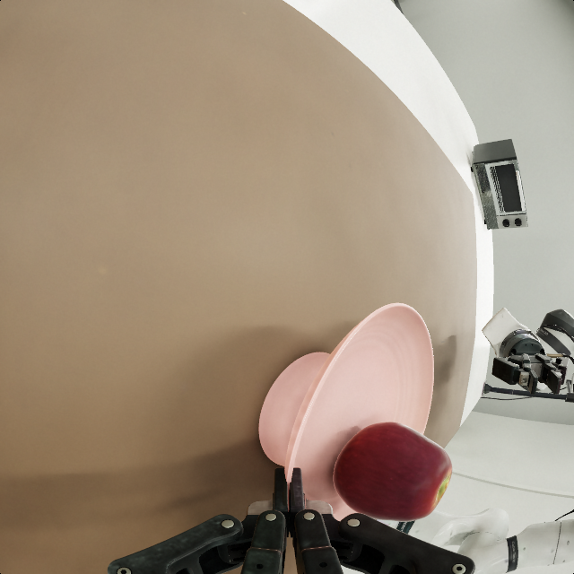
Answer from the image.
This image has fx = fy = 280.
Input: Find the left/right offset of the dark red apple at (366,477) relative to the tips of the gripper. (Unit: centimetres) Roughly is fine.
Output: right: 5 cm
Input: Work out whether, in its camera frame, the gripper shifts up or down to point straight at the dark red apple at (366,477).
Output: down
